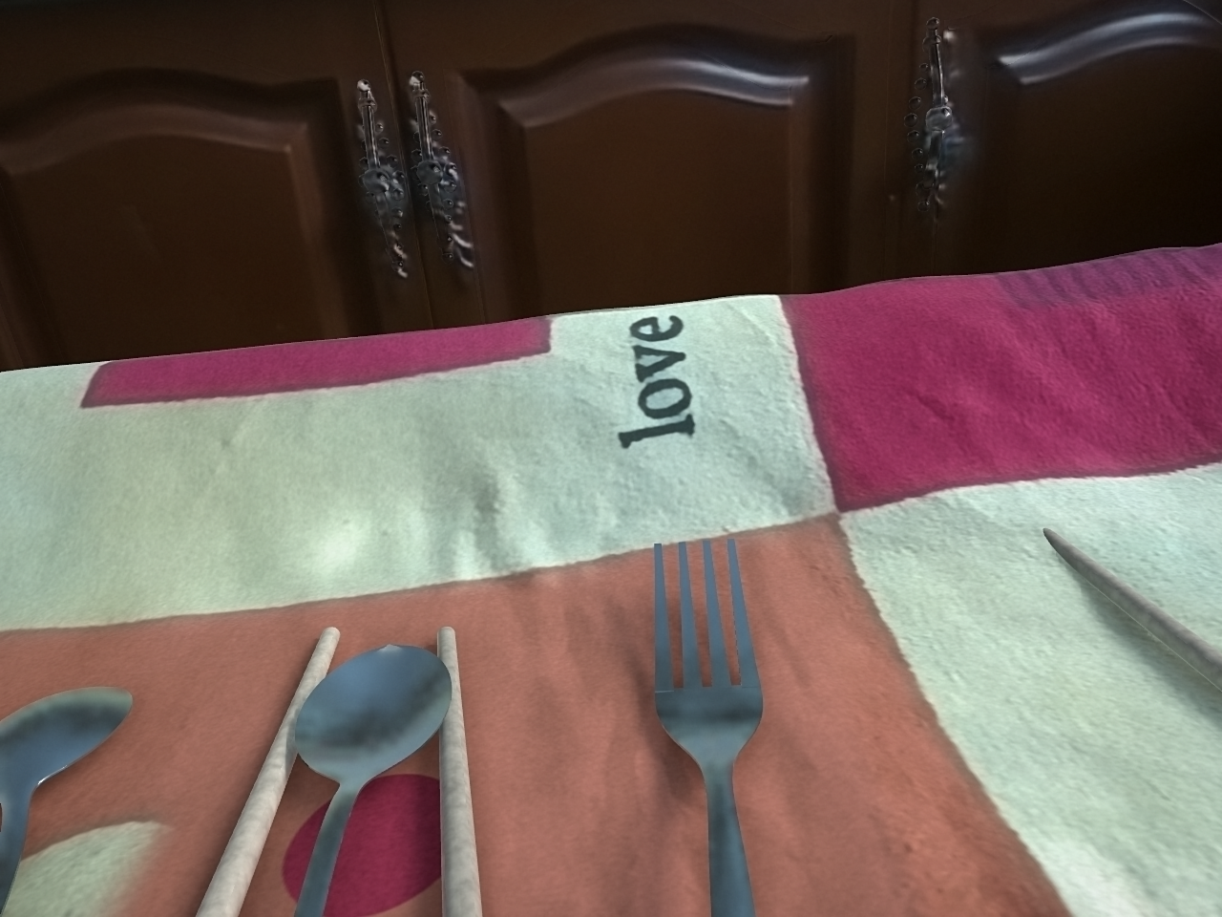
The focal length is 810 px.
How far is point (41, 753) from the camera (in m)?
0.176
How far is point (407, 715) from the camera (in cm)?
18.5
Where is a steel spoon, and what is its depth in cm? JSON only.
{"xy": [373, 693], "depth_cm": 19.2}
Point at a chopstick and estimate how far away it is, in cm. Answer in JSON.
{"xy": [273, 784], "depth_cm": 16.5}
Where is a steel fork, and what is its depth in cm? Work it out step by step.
Location: (718, 716)
Edge pixels: (663, 728), (757, 727)
Apparent size = sqrt((757 - 663)**2 + (728 - 727)**2) = 94 px
Physical size ~ 2.0 cm
Depth = focal length * physical size / apparent size = 810 * 2.0 / 94 = 17.2 cm
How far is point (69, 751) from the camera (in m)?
0.177
